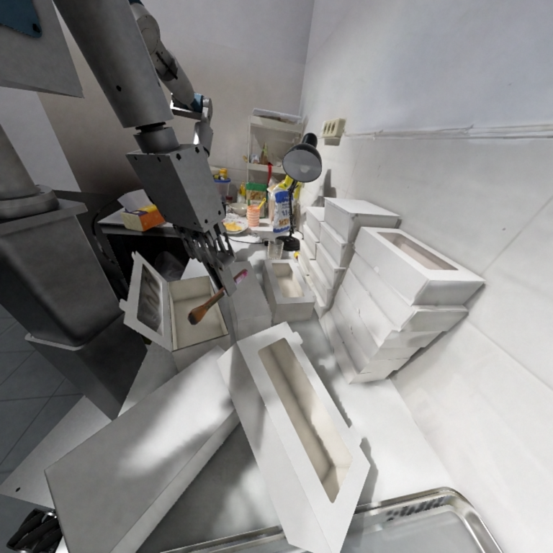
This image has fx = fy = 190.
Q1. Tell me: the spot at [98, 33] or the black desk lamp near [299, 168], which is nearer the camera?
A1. The spot at [98, 33]

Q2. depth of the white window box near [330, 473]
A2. Roughly 249 mm

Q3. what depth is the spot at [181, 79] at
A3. Roughly 560 mm

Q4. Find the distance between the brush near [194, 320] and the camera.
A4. Roughly 299 mm

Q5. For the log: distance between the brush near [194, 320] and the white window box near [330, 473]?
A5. Roughly 285 mm

